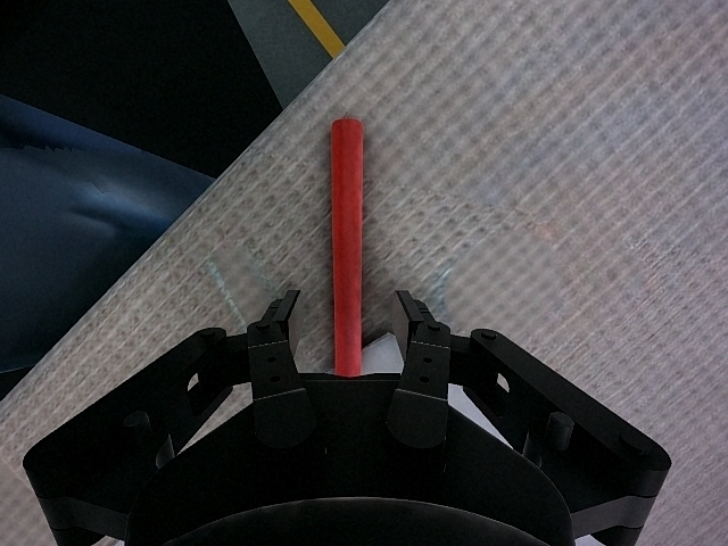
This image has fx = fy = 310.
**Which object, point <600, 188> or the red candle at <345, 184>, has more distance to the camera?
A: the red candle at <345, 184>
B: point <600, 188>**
B

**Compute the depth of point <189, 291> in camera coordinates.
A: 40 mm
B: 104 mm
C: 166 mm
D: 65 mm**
C

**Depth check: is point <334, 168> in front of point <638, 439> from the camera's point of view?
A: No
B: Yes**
A

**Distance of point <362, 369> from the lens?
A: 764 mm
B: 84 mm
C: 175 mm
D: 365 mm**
C

